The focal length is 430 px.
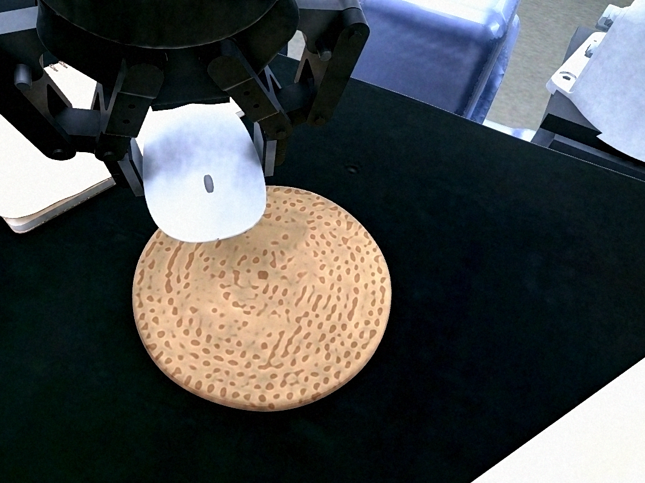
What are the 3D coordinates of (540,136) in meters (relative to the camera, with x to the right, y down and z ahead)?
(0.242, -0.117, 0.489)

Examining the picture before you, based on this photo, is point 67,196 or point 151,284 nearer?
point 151,284

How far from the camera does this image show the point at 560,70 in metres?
0.44

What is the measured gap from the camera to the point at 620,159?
39.2 cm

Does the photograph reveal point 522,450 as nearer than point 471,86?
Yes

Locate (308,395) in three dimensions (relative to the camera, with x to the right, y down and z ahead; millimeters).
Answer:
(-7, 79, 222)

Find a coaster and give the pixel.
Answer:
(285,325)

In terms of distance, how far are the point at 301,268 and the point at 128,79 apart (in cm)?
15.5

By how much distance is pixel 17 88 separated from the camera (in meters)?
0.14

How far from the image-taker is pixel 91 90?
35.3 centimetres

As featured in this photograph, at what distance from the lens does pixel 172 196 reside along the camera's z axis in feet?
0.68

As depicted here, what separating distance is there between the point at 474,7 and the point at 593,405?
1.380 ft

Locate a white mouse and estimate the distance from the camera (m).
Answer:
(222, 166), 0.213 m

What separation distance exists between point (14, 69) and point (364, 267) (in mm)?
200

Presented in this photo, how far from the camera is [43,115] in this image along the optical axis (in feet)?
0.51

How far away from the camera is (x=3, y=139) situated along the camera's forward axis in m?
0.31

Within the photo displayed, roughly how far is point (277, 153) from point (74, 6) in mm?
131

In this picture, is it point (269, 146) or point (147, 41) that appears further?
point (269, 146)

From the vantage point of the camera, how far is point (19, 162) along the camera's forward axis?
0.29 metres
